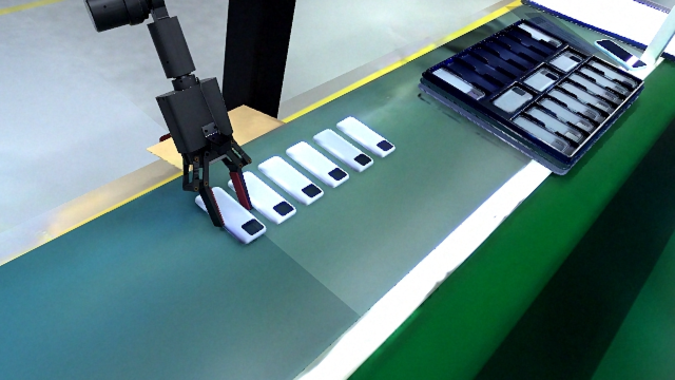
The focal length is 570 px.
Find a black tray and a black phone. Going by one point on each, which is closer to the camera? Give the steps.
Black tray: pixel (438, 89), depth ≈ 136.7 cm
Black phone: pixel (608, 49), depth ≈ 177.2 cm
Depths: 136.7 < 177.2
Answer: black tray
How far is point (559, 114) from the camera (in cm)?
137.4
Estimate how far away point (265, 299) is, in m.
0.87
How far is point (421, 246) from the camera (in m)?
1.01
